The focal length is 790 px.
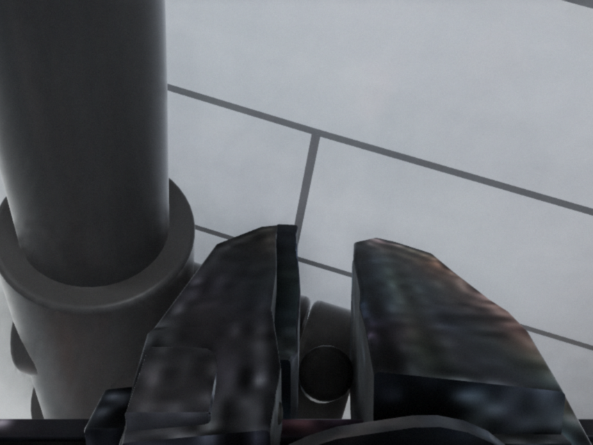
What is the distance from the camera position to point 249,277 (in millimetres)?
99

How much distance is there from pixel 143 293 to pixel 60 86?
0.137 ft

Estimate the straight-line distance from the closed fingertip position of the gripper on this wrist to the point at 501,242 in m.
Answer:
0.039

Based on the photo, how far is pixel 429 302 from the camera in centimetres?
9.0

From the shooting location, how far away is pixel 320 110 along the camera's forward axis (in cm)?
13.1

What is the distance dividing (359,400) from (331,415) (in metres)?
0.044

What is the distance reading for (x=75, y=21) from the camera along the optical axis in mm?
81

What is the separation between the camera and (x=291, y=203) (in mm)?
151

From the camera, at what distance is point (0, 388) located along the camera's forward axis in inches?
6.98

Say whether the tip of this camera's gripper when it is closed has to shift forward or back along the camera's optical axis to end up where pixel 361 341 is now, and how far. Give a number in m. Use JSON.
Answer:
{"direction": "back", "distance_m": 0.038}

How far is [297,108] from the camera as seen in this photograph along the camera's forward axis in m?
0.132

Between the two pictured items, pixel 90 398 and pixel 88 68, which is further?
pixel 90 398

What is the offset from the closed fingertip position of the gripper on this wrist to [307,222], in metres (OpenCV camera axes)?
(-0.002, -0.011, 0.031)

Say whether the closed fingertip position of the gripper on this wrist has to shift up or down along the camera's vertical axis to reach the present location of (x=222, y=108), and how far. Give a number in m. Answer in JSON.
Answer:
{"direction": "up", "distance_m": 0.031}

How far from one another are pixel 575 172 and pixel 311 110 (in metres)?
0.044

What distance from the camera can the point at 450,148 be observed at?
13.0 cm

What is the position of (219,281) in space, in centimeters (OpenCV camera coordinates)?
(-1.0, 0.7, 10.0)

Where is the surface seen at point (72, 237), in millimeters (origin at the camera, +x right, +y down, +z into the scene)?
(-31, 2, 110)

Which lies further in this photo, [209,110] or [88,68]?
[209,110]

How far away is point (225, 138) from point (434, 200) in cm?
3.9

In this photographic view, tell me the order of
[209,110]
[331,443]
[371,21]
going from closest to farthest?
[331,443], [371,21], [209,110]

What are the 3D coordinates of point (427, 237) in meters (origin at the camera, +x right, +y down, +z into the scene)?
(0.025, 0.003, 0.148)

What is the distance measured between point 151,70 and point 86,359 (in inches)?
2.20

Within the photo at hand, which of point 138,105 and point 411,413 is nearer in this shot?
point 411,413

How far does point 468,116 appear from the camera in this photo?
0.124m

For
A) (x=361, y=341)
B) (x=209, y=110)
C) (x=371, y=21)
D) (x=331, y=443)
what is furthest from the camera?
(x=209, y=110)
